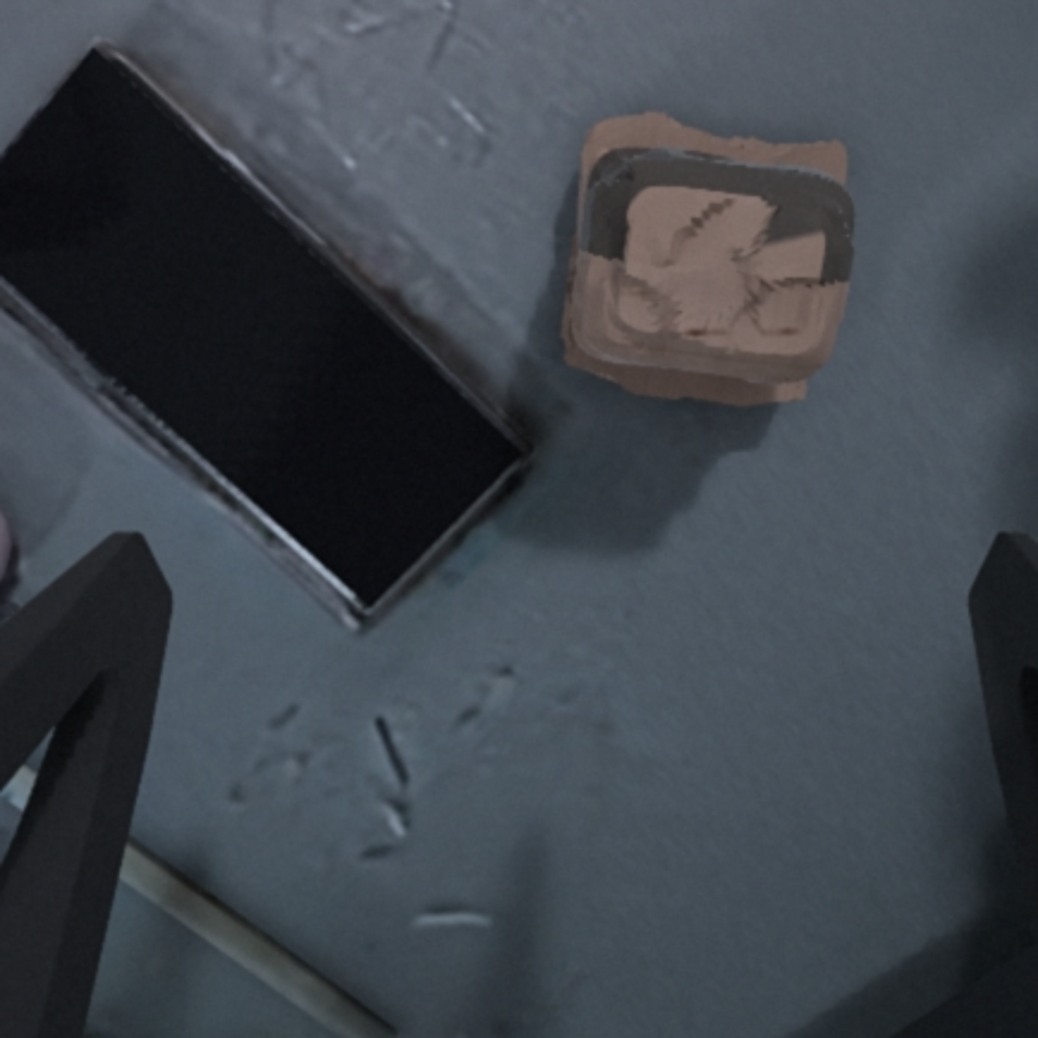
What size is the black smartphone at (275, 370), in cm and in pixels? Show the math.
True size ≈ 16.5 cm
Opposite edges: (19, 129), (449, 535)
Apparent size = √((449 - 19)² + (535 - 129)²) = 591 px
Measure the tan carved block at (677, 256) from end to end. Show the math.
True size ≈ 6.6 cm
Opposite edges: (571, 244), (851, 277)
Apparent size = √((851 - 571)² + (277 - 244)²) = 282 px
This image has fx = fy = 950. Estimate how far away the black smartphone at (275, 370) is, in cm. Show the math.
Distance from the camera = focal length × true size / apparent size = 950 × 16.5 / 591 = 26.5 cm
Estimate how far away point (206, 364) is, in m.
0.276
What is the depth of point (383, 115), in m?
0.271
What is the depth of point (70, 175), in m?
0.267
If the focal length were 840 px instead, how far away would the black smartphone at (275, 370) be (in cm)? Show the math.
Distance from the camera = focal length × true size / apparent size = 840 × 16.5 / 591 = 23.5 cm
